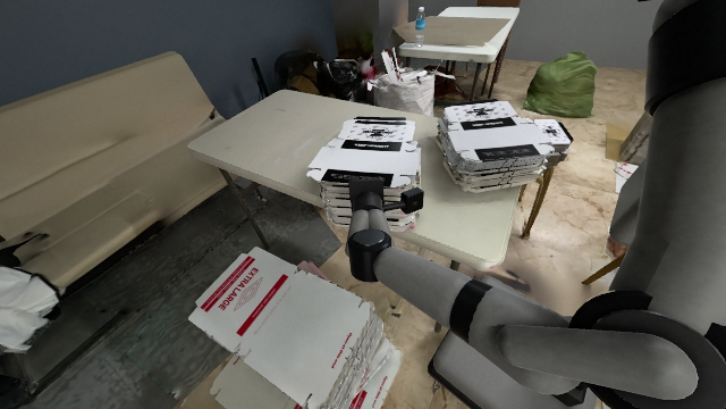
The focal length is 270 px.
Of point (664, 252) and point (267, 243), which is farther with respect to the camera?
point (267, 243)

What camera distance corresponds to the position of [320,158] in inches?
26.83

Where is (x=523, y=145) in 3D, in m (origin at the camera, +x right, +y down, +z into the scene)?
(0.451, -0.164, 0.746)

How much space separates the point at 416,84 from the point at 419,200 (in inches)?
52.33

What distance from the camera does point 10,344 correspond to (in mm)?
974

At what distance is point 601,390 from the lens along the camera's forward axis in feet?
0.61

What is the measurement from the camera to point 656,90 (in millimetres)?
202

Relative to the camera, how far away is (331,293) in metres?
1.03

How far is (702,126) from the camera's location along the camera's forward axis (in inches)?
6.85

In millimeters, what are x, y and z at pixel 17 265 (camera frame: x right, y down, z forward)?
(-1459, 256, 1121)

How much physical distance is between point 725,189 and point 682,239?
0.119 feet

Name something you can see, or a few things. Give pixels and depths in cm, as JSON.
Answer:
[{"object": "clear water bottle", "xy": [421, 14], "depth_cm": 159.5}, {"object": "flattened cardboard box", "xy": [372, 139], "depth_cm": 74.9}]

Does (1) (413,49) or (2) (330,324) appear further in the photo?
(1) (413,49)

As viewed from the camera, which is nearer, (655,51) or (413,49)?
(655,51)

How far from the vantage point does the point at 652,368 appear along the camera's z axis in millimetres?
155

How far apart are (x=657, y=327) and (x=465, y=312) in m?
0.13

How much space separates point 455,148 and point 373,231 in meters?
0.49

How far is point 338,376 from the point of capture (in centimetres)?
84.6
